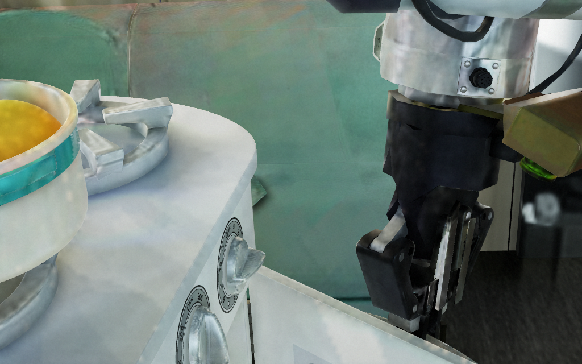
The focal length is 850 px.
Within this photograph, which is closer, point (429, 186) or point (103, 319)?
point (103, 319)

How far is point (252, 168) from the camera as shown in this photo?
0.548 meters

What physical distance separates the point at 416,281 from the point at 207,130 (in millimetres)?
179

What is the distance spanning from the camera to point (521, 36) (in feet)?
1.539

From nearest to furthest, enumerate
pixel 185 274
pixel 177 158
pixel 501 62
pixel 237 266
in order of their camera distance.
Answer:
pixel 185 274 < pixel 501 62 < pixel 237 266 < pixel 177 158

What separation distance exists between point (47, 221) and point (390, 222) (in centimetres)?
20.6

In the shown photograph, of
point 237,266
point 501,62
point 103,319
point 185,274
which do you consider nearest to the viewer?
point 103,319

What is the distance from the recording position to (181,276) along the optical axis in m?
0.431

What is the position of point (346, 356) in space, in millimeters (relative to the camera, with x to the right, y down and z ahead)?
(37, 116, 565)

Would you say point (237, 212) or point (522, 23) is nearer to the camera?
point (522, 23)

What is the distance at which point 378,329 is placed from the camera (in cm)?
53.4

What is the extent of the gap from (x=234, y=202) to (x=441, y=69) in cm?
14.4

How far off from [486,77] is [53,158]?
0.753 ft

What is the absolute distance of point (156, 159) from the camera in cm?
54.4

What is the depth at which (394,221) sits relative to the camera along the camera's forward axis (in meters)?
0.502

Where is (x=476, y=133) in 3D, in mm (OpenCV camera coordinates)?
(105, -27, 485)

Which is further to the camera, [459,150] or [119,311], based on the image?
[459,150]

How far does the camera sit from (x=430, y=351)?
0.512 m

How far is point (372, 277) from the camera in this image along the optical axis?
50.6 centimetres

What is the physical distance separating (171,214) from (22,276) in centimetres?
9.1

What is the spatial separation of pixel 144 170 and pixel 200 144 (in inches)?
2.06

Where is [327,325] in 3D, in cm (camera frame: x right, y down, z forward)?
(2.4, 9.5, 56.7)

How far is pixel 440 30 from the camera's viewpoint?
1.247 feet
